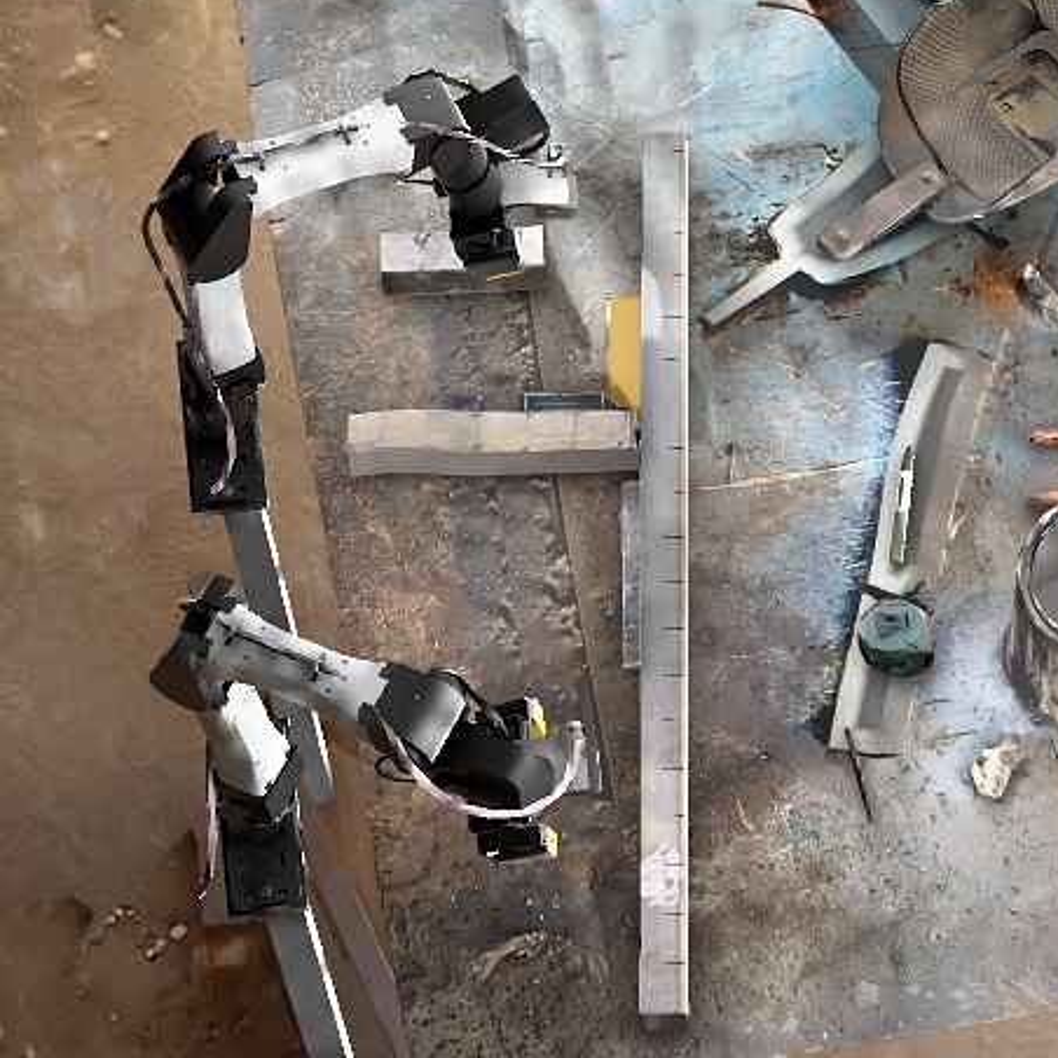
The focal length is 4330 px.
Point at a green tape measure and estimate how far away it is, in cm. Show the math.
Pixel: (895, 621)
Edge pixels: (895, 599), (895, 676)
Size in the image = 676 - 599 = 77 px
Actual size ≈ 8.1 cm
Distance = focal length · actual size / size in the image = 4330 · 8.1 / 77 = 455.5 cm
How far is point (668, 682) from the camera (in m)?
4.400
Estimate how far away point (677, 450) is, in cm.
452.3
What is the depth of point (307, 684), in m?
3.928
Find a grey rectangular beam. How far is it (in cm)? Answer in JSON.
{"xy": [656, 284], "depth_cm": 461.6}
